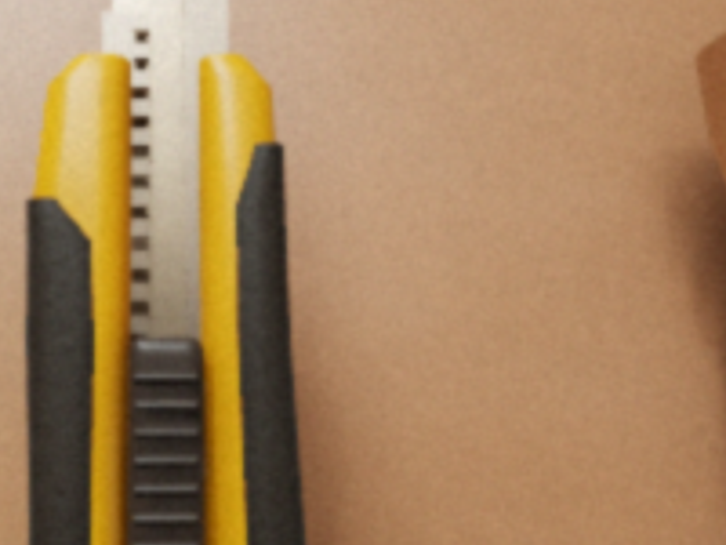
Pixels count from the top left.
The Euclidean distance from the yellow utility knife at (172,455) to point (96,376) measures 0.6 in.
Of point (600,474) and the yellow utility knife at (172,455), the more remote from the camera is point (600,474).
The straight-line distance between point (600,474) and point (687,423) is 0.9 in.
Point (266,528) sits 3.7 in from the camera.
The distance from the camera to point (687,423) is 7.2 in.
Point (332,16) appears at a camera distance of 7.0 in.
